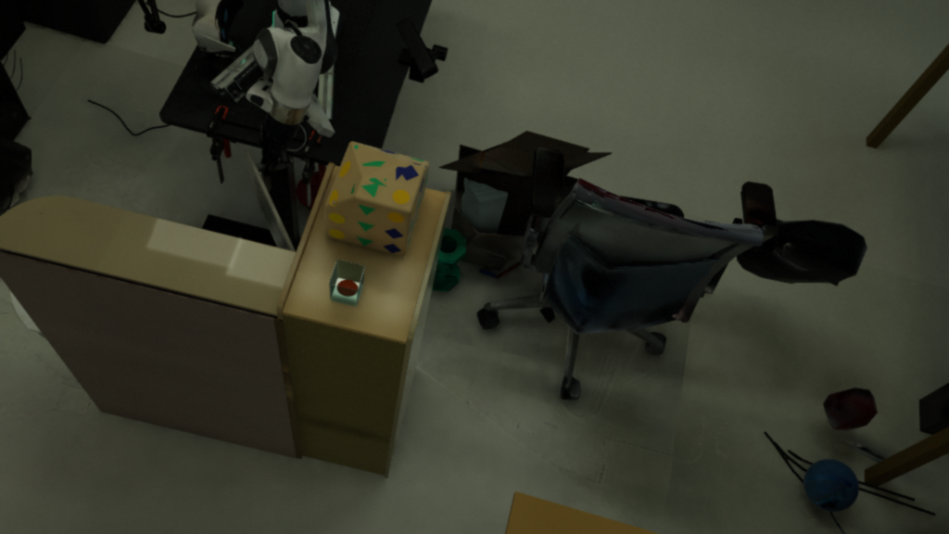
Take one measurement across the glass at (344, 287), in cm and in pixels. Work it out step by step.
True size ≈ 9.2 cm
Endpoints: (341, 304), (351, 262)
Apparent size = sqrt((351 - 341)^2 + (304 - 262)^2) = 43 px
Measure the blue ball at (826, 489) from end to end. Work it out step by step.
True size ≈ 16.1 cm
Endpoints: (813, 503), (849, 467)
Apparent size = sqrt((849 - 813)^2 + (503 - 467)^2) = 51 px
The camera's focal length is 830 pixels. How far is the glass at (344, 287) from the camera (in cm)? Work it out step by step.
Distance = focal length * true size / apparent size = 830 * 9.2 / 43 = 177.6 cm
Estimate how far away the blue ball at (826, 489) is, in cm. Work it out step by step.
Distance = focal length * true size / apparent size = 830 * 16.1 / 51 = 262.0 cm
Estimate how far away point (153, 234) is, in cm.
174.4
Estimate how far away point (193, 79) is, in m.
2.312
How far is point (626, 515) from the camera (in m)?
2.595
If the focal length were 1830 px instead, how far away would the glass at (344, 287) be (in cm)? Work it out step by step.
Distance = focal length * true size / apparent size = 1830 * 9.2 / 43 = 391.5 cm
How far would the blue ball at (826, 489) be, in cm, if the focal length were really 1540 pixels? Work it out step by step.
Distance = focal length * true size / apparent size = 1540 * 16.1 / 51 = 486.2 cm
